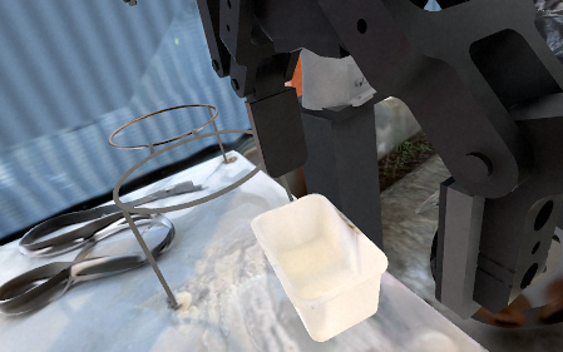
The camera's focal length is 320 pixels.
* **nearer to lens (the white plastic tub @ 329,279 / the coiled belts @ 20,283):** the white plastic tub
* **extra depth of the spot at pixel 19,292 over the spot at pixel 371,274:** 16 centimeters
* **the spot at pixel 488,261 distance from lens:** 7 centimeters
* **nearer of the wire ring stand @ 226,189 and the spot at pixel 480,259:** the spot at pixel 480,259
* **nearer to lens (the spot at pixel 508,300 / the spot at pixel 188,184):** the spot at pixel 508,300
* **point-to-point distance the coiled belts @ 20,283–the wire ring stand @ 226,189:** 33 centimeters
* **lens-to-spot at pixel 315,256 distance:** 36 centimeters
